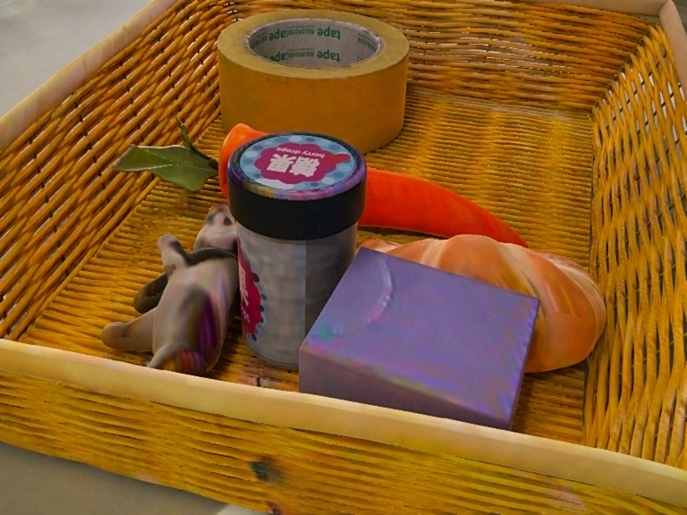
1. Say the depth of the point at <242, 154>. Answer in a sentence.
From where the picture was taken, the point at <242, 154> is about 28.3 cm away.
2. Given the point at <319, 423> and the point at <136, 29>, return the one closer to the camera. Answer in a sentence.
Of the point at <319, 423> and the point at <136, 29>, the lower depth value goes to the point at <319, 423>.
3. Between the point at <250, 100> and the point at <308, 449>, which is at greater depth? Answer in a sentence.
Of the point at <250, 100> and the point at <308, 449>, the one sitting further away is the point at <250, 100>.
